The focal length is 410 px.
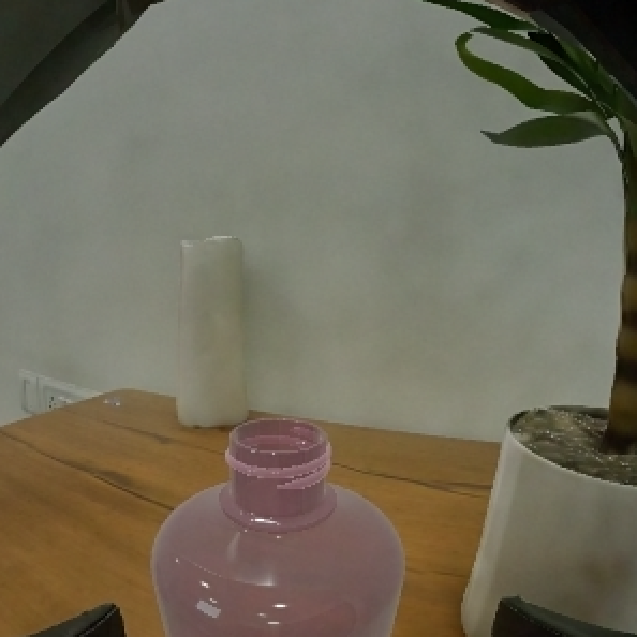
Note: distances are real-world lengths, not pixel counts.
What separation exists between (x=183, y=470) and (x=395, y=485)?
0.597ft

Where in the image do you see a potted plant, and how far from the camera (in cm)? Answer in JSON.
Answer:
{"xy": [578, 507], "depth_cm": 10.7}

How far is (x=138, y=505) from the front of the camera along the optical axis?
0.841 ft

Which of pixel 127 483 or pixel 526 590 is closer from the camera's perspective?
pixel 526 590

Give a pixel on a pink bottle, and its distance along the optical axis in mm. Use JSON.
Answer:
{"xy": [273, 582], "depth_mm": 66}

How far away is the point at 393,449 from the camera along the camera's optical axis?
388 millimetres

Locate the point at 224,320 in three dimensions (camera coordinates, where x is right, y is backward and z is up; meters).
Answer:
(-0.100, -0.425, -0.002)

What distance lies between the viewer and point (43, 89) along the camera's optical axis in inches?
0.51

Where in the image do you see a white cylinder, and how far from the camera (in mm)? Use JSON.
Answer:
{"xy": [217, 406], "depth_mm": 425}

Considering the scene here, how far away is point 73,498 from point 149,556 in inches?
3.91

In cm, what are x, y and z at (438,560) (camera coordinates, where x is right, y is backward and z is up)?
(7.6, -21.0, -14.6)

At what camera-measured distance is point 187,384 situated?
1.385 ft

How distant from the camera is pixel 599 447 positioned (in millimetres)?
140

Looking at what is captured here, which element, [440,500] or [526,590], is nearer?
[526,590]

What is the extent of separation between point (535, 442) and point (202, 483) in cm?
25.5

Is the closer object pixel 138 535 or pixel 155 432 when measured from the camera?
pixel 138 535

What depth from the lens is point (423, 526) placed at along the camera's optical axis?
250 mm

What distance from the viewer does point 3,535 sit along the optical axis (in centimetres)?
18.5

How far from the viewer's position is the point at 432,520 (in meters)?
0.258

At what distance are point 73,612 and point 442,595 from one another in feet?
0.649
